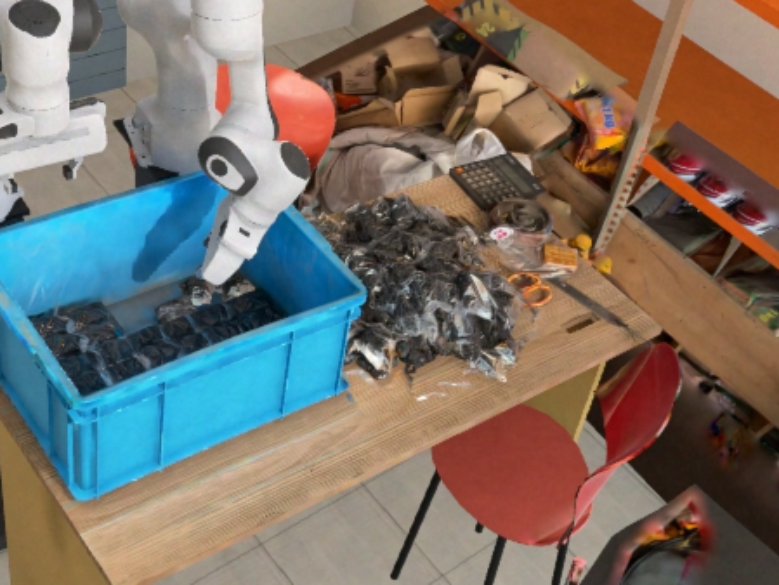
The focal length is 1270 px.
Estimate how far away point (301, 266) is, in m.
2.292
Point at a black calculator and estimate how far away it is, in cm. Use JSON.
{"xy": [509, 179], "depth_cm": 284.7}
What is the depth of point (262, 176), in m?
2.084
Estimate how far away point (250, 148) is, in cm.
207.7
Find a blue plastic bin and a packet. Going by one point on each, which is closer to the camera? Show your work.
Blue plastic bin: at (307, 348), depth ≈ 217.2 cm
Packet: at (458, 346), depth ≈ 240.8 cm
Depths: 217.2 < 240.8
Answer: blue plastic bin
